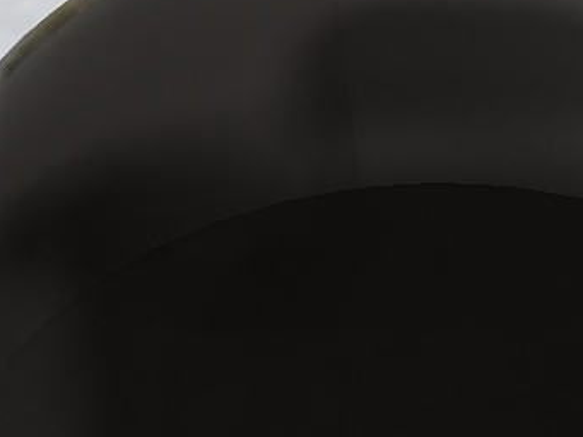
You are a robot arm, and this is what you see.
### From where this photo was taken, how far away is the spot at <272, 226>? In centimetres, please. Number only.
8

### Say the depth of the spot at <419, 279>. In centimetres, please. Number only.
9

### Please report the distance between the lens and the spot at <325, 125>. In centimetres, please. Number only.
8

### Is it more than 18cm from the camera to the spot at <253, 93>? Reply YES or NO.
NO

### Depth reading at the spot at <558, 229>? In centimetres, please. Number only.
8

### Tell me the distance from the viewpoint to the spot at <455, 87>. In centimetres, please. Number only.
8

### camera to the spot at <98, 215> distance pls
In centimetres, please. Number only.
9

